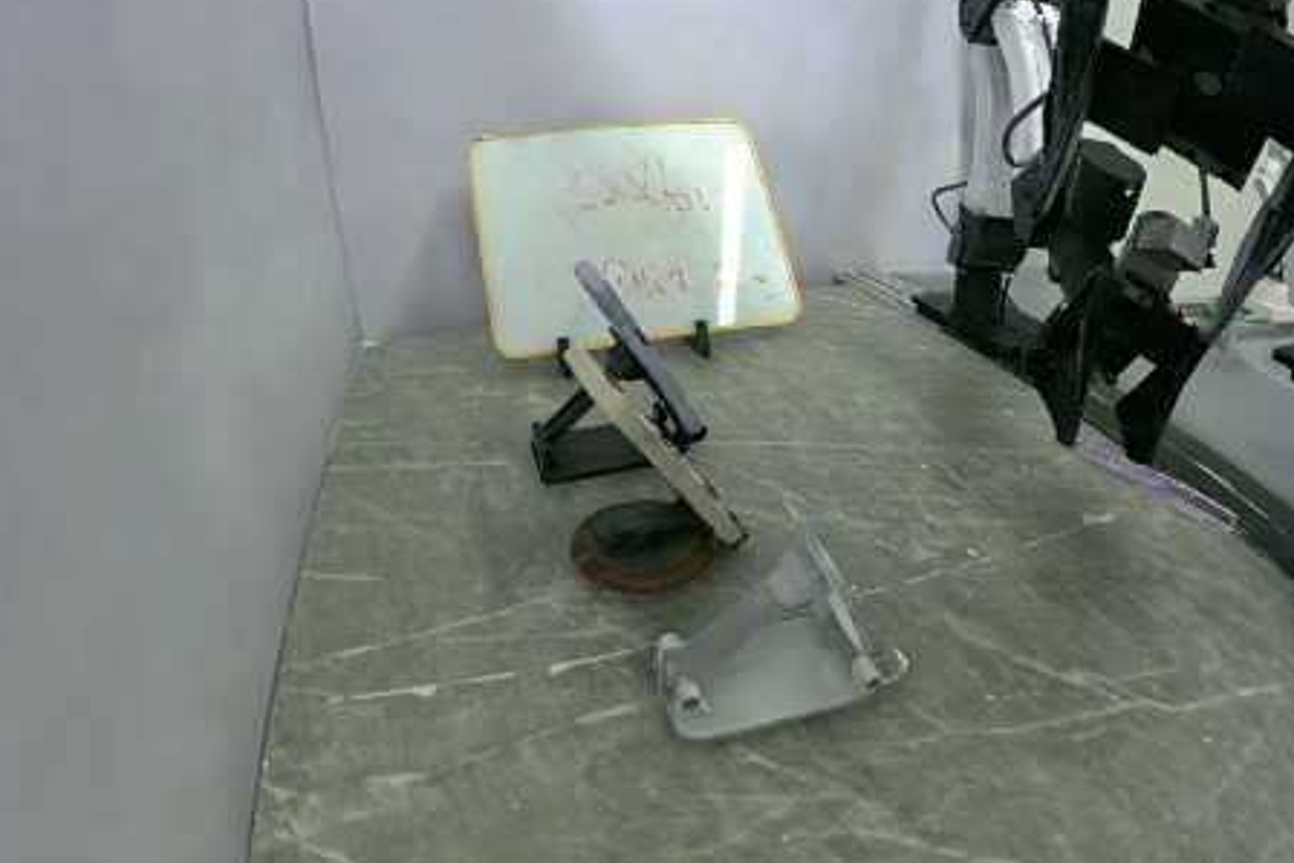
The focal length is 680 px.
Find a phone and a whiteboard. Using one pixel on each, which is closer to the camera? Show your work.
Phone: pixel (613, 313), depth ≈ 45.9 cm
Whiteboard: pixel (711, 223), depth ≈ 73.8 cm
Compare the depths: 45.9 < 73.8
Closer to the camera: phone
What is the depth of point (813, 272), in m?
0.983
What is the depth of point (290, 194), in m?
0.584
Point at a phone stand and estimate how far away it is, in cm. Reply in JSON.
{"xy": [662, 549], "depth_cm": 42.7}
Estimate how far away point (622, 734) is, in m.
0.318
